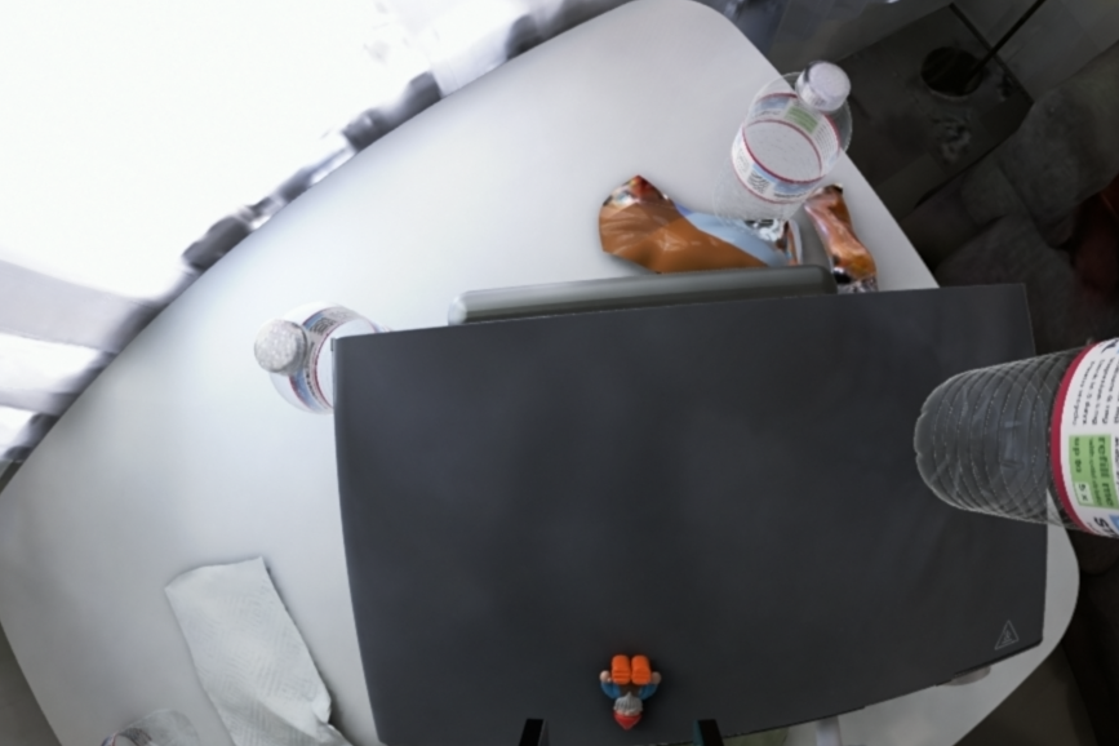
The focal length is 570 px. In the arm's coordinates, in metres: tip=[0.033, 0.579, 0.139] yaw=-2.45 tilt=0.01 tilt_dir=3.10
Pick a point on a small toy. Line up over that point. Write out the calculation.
Small toy: pixel (635, 689)
Going straight down, the gripper lands at: (618, 676)
Offset right in the picture: about 0.007 m
Offset up in the picture: about -0.006 m
Picture right, in the arm's axes = (cos(yaw), sin(yaw)) = (cos(-2.45), sin(-2.45)) = (-0.770, -0.638)
Picture up, in the arm's axes = (-sin(yaw), cos(yaw)) = (0.638, -0.770)
Move = offset right * picture right + offset up * picture up = 0.007 * (-0.770, -0.638) + (-0.006) * (0.638, -0.770) = (-0.009, 0.000) m
New position = tip + move = (0.033, 0.579) + (-0.009, 0.000) = (0.024, 0.579) m
Length of the move = sqrt((-0.009)^2 + 0.000^2) = 0.009 m
Lined up already (within 0.02 m)? 0.009 < 0.02, so yes
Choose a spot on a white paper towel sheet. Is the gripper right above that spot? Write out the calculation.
White paper towel sheet: pixel (249, 631)
Going straight down, the gripper lands at: (618, 676)
Offset right in the picture: about -0.332 m
Offset up in the picture: about -0.094 m, ignoring height (the point only appears above the landing spot because of the viewpoint)
Picture right, in the arm's axes = (cos(yaw), sin(yaw)) = (cos(-2.45), sin(-2.45)) = (-0.770, -0.638)
Picture up, in the arm's axes = (-sin(yaw), cos(yaw)) = (0.638, -0.770)
Move = offset right * picture right + offset up * picture up = -0.332 * (-0.770, -0.638) + (-0.094) * (0.638, -0.770) = (0.196, 0.284) m
New position = tip + move = (0.033, 0.579) + (0.196, 0.284) = (0.229, 0.863) m
Length of the move = sqrt(0.196^2 + 0.284^2) = 0.345 m
Lined up (within 0.02 m)? 0.345 >= 0.02, so no
